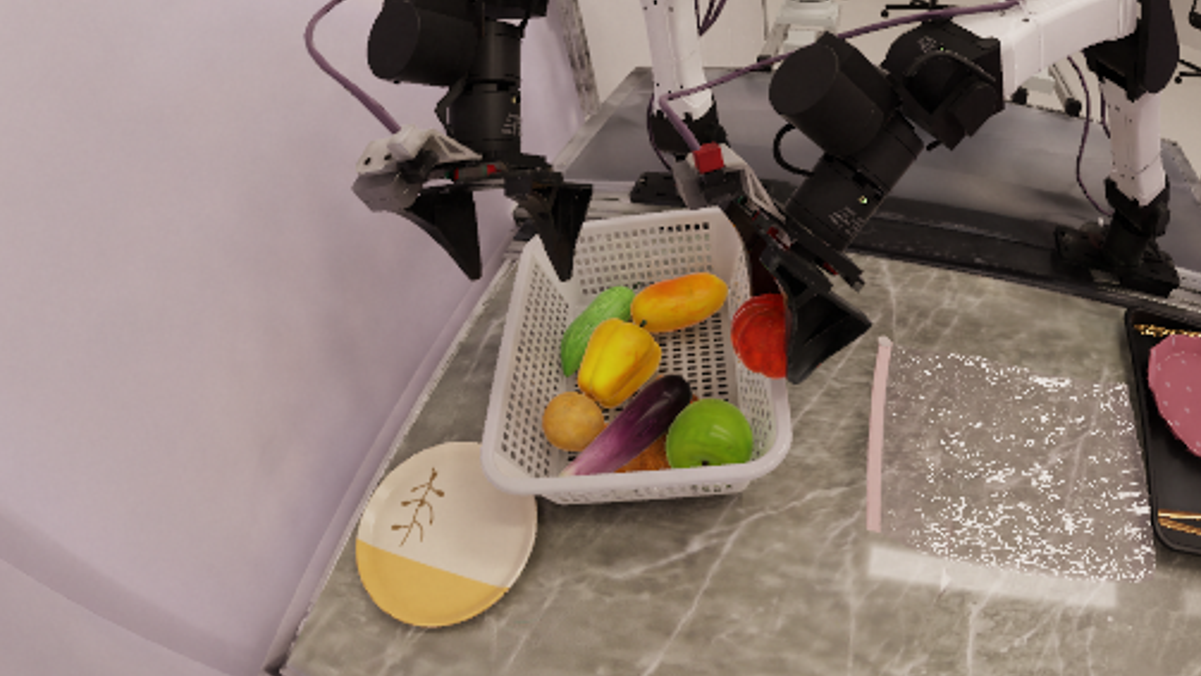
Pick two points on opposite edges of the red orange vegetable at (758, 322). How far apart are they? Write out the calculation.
Actual size ≈ 6.2 cm
Edge pixels: (758, 296), (758, 372)
Apparent size = 372 - 296 = 76 px
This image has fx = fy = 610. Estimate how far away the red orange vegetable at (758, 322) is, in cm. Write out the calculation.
Distance = focal length × actual size / apparent size = 610 × 6.2 / 76 = 49.8 cm
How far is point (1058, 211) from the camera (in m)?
0.765
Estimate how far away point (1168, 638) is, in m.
0.403
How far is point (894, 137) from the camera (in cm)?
37.8
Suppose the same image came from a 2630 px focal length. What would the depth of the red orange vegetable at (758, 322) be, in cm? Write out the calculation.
Distance = focal length × actual size / apparent size = 2630 × 6.2 / 76 = 214.6 cm
